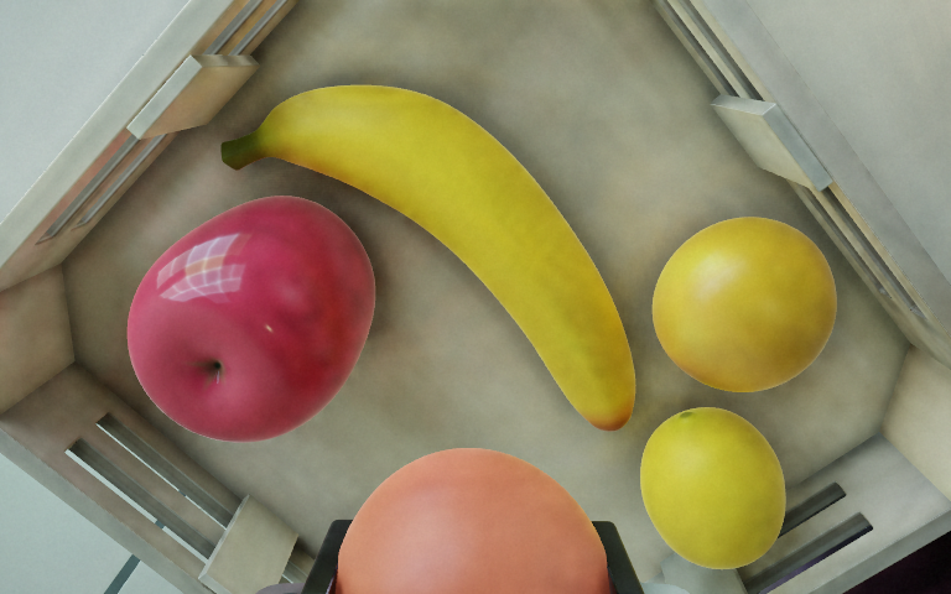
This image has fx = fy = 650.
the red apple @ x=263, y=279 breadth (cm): 8.6
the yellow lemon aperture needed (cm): 5.3
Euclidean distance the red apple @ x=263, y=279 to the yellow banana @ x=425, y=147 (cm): 6.5
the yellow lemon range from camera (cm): 22.9
